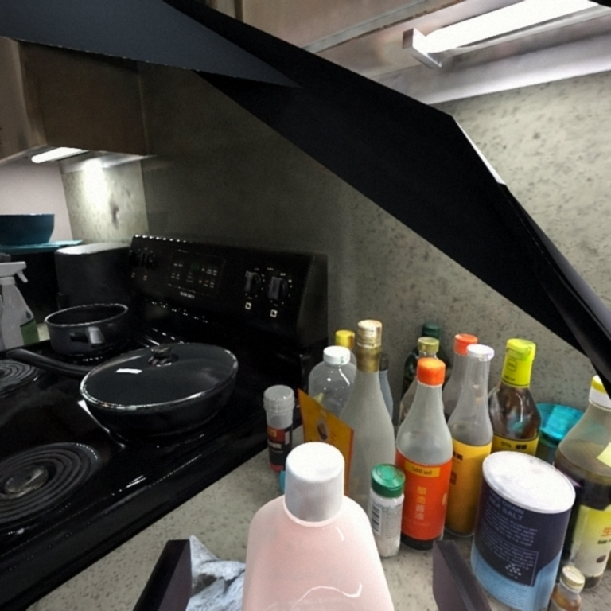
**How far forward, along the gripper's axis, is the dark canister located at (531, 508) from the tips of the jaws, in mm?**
207 millimetres

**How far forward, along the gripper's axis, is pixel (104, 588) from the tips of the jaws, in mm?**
256 millimetres

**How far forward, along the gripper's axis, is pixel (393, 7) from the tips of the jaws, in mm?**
180 millimetres

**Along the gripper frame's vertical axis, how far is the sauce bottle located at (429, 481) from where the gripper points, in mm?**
144 millimetres down

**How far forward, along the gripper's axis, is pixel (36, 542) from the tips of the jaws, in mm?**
249 millimetres

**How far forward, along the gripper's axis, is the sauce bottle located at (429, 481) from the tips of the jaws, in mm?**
276 millimetres

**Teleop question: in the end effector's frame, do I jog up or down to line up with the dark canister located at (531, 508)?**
down

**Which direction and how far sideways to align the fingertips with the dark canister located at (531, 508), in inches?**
8.8 inches right

